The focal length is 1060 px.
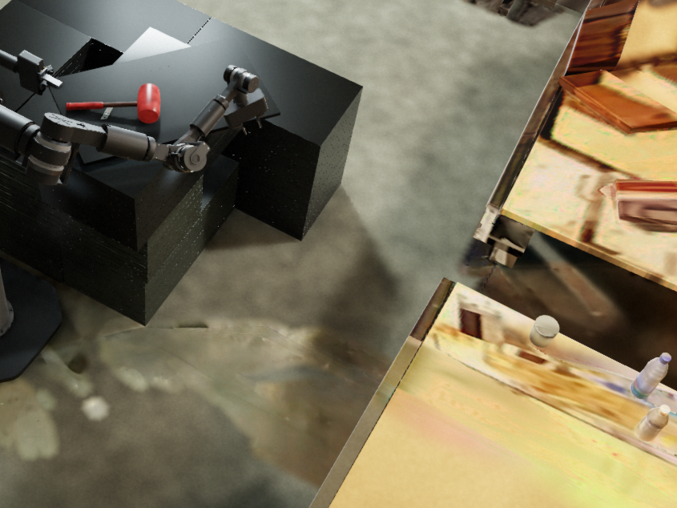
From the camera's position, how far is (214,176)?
13.735 ft

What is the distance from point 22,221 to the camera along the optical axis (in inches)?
155.54

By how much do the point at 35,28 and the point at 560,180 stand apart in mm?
2092

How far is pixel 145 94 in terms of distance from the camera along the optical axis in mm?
3453

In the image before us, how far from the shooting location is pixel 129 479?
3723mm

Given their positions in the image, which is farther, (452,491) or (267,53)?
(267,53)

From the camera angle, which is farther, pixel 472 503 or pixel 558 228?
pixel 558 228

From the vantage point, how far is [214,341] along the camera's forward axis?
4099 millimetres

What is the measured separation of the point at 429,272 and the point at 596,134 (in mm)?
915

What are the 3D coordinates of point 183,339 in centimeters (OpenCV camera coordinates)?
(-59.9, 33.0, 408.5)

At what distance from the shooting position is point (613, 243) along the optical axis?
367.6cm

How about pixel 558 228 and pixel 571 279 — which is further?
pixel 571 279

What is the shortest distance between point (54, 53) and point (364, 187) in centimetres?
143.8

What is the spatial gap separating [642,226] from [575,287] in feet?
2.668

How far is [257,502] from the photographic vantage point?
3.745m

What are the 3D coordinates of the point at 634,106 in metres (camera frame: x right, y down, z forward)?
(1.127, -0.559, 4.043)

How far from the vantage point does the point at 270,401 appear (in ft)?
13.078
